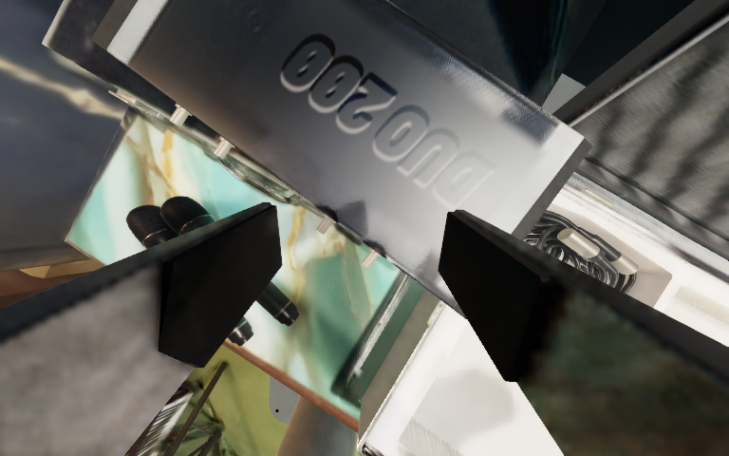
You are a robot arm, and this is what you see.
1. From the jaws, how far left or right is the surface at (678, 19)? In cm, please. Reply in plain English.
The left/right gap between the gripper fingers and the surface at (678, 19) measures 21.4cm to the right.
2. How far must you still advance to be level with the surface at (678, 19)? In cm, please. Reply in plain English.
Looking down the gripper's axis, the fingertips are behind the surface at (678, 19) by 10.0cm.
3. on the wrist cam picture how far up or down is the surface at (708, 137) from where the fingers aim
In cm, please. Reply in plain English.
Aligning the fingers with the surface at (708, 137), as seen in the wrist camera, takes a vertical move of 4.8cm up.
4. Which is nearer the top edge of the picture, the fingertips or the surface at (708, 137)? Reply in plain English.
The surface at (708, 137) is closer to the top edge than the fingertips.
